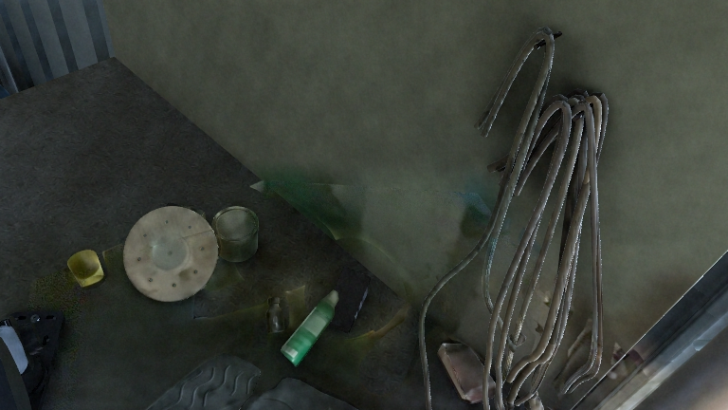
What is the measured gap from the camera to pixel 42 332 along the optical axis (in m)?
0.76

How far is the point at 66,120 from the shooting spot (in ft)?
3.45

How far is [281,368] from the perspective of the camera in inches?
30.79

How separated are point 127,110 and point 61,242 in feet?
1.05

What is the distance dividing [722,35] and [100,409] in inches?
30.10

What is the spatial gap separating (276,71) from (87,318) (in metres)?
0.44

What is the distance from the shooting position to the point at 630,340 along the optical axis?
608 millimetres

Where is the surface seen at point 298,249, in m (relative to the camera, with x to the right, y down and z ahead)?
(-0.107, 0.071, 0.921)

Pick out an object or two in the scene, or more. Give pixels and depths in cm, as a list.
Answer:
- green plastic bottle (315, 319): 77.5 cm
- flat black block (352, 296): 83.6 cm
- round disk (175, 244): 83.5 cm
- cylindrical container (232, 237): 85.3 cm

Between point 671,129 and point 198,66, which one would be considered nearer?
point 671,129

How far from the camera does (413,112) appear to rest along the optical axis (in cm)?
66.3

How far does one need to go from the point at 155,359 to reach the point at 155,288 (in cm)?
10.7

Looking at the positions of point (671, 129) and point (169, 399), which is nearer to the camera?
point (671, 129)

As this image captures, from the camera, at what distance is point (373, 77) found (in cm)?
68.0

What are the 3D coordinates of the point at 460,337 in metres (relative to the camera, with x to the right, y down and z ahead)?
(0.140, 0.192, 0.827)

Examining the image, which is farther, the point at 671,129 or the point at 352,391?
the point at 352,391

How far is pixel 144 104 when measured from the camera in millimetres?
1105

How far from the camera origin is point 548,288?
0.65m
